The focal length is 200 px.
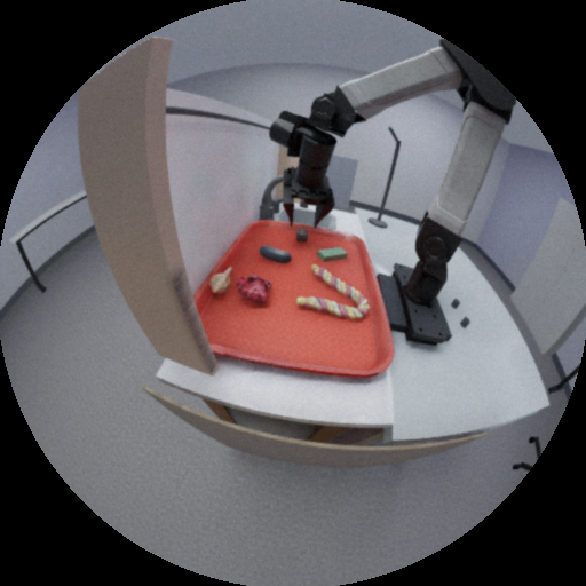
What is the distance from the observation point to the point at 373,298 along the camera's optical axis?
0.334m

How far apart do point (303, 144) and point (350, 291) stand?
10.33 inches

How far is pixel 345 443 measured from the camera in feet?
1.185

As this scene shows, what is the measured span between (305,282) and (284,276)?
39 mm

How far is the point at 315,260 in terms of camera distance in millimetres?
419

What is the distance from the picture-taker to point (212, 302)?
299 millimetres

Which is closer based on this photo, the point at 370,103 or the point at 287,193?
the point at 370,103

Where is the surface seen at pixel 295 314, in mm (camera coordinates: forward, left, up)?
(300, -4, -31)

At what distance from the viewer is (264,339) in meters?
0.261

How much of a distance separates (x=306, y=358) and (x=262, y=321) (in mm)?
83

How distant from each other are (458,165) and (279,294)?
13.24 inches

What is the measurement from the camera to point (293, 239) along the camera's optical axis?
0.480m

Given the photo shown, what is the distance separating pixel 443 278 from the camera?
0.819 ft

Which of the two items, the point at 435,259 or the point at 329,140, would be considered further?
the point at 329,140

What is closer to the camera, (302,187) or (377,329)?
(377,329)

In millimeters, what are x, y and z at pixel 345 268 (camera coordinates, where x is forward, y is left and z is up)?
(409, -107, 51)

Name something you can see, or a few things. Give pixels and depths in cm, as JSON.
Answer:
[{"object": "tan seashell", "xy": [223, 280], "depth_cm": 29.8}, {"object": "multicoloured twisted rope", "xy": [355, 295], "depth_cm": 32.5}]

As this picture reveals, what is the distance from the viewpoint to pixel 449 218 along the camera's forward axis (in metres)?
0.211
